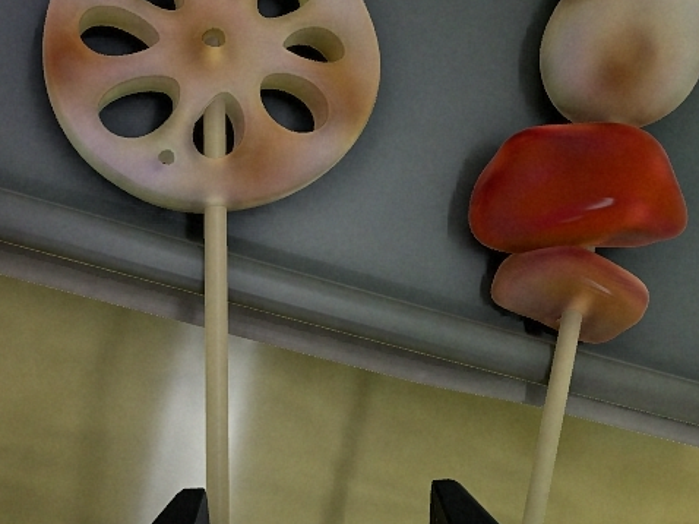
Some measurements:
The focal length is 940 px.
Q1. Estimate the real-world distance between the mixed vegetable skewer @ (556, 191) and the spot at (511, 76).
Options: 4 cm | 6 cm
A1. 4 cm

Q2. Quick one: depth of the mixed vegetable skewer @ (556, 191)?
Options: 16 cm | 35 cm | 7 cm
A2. 16 cm

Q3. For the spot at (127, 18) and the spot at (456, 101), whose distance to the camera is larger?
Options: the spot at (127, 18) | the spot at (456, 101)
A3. the spot at (456, 101)

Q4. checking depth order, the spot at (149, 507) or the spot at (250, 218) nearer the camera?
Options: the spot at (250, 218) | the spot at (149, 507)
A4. the spot at (250, 218)

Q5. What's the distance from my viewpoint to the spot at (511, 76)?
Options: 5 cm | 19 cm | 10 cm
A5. 19 cm

